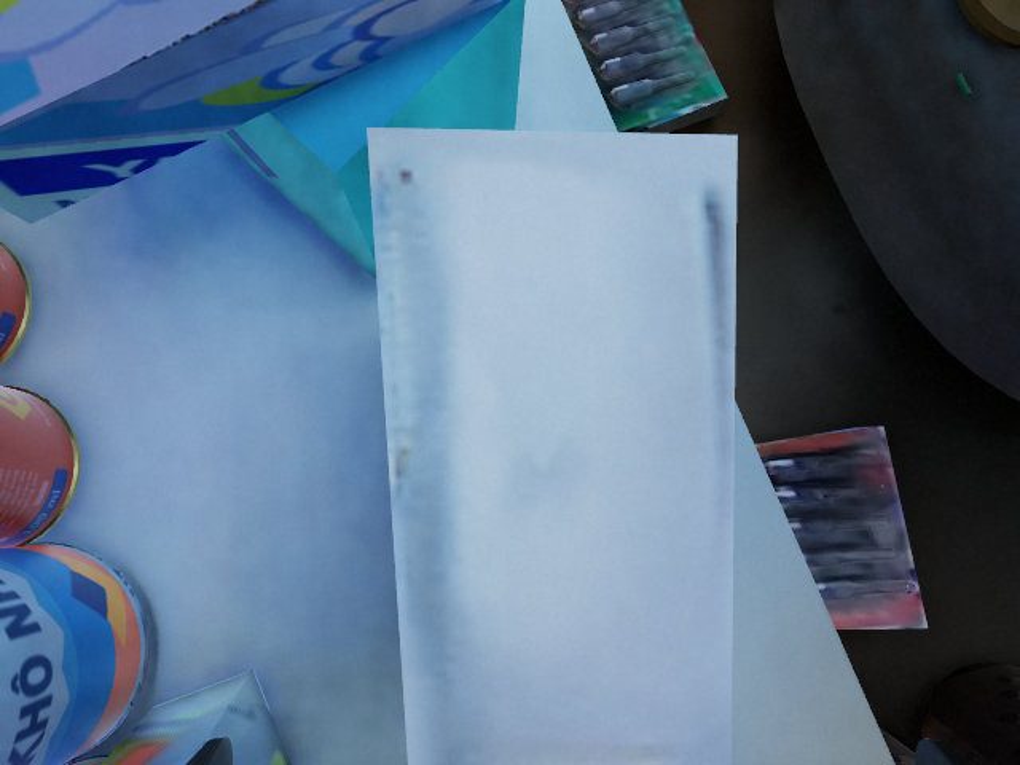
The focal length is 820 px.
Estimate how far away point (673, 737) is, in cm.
13.0
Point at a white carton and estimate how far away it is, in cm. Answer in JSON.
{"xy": [513, 341], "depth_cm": 13.6}
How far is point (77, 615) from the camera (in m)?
0.225
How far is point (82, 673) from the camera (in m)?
0.220
